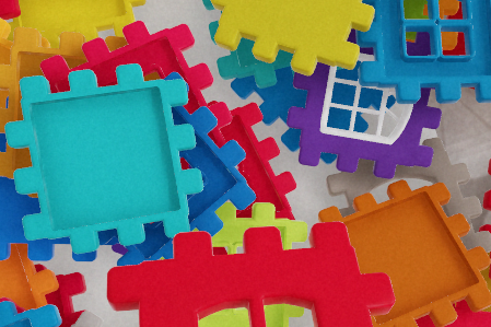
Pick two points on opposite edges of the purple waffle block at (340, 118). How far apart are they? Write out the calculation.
Physical size ≈ 5.0 cm
Endpoints: (288, 110), (422, 132)
Size in pixels = sqrt((422 - 288)^2 + (132 - 110)^2) = 136 px
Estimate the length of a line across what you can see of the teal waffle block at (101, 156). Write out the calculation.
Physical size ≈ 5.5 cm
Endpoints: (14, 172), (195, 140)
Size in pixels = sqrt((195 - 14)^2 + (172 - 140)^2) = 184 px
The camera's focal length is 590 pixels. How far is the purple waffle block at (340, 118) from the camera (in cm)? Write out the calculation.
Depth = focal length * physical size / size in pixels = 590 * 5.0 / 136 = 21.7 cm
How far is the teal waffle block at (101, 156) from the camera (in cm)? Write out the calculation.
Depth = focal length * physical size / size in pixels = 590 * 5.5 / 184 = 17.6 cm
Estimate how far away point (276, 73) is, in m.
0.225
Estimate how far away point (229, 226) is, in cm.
21.4
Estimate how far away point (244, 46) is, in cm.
22.4
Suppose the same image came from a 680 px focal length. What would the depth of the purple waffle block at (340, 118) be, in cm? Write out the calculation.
Depth = focal length * physical size / size in pixels = 680 * 5.0 / 136 = 25.0 cm
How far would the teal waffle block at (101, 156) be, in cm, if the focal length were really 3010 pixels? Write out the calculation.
Depth = focal length * physical size / size in pixels = 3010 * 5.5 / 184 = 90.0 cm
